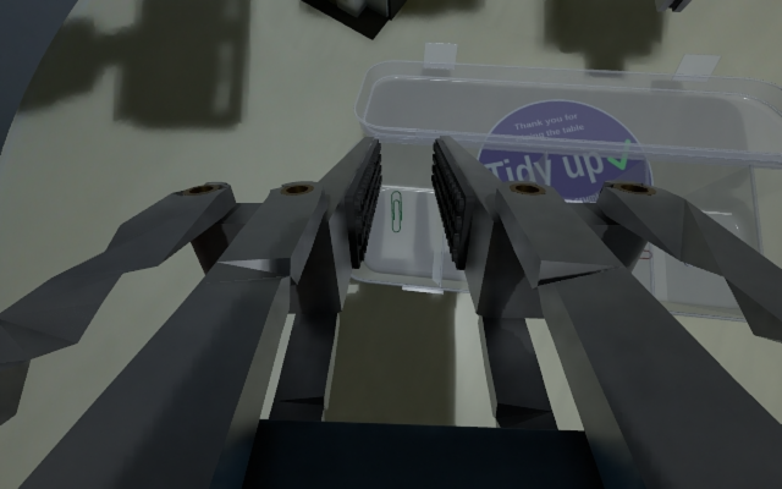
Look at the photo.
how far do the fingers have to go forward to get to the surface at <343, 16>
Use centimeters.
17.7 cm
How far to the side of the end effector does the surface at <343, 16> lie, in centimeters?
Left 5.6 cm
